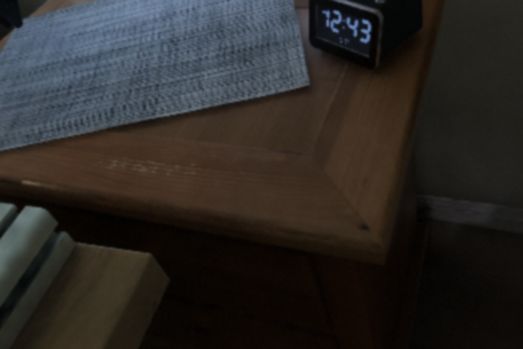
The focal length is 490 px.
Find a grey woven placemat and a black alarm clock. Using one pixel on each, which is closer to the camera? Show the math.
Grey woven placemat: at (52, 91), depth ~ 61.8 cm
Black alarm clock: at (363, 26), depth ~ 49.7 cm
Comparison: 49.7 < 61.8
Answer: black alarm clock
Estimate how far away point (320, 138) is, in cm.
46.4
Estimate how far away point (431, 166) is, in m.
1.013
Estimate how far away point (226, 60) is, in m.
0.588
